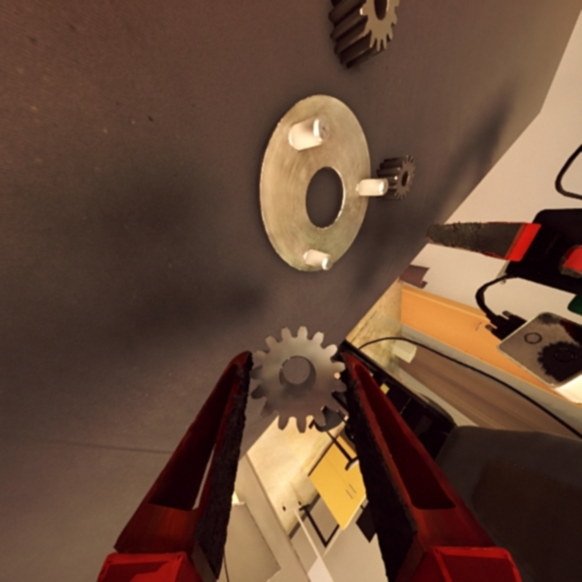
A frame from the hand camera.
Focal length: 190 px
Figure out the distance from the fingertips to the silver carrier plate at <297, 143>. Give it in cm. No need to be exact. Write numbers in words. Fourteen centimetres
how far do I still have to push forward to be even with the silver planetary gear at <354, 26>
Give it in cm. No need to be exact. Write numbers in words. Ten centimetres
Checking alignment with the silver planetary gear at <354, 26>: does the arm go left or right? Right
